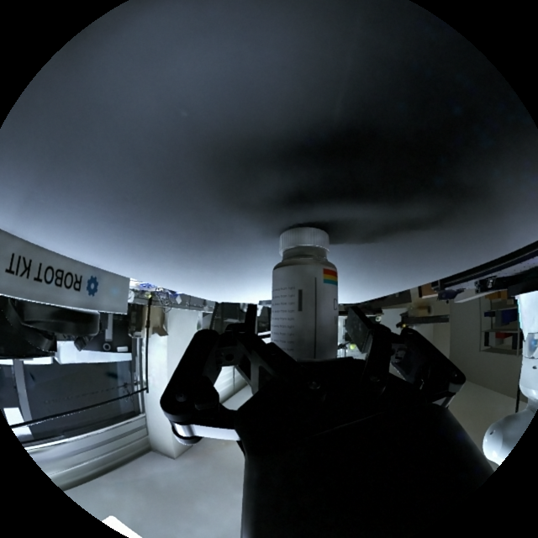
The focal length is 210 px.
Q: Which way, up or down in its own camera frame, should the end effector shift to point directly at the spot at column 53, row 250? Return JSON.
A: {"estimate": "up"}
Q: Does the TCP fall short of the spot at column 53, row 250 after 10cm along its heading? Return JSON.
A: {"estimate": false}
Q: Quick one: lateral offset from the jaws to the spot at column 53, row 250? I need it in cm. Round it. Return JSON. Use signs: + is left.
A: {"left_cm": 36}
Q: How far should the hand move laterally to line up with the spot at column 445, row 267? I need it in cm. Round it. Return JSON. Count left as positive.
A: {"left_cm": -25}
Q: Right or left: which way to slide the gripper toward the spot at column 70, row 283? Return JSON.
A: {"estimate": "left"}
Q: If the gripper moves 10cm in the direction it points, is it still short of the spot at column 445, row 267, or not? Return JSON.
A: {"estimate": false}
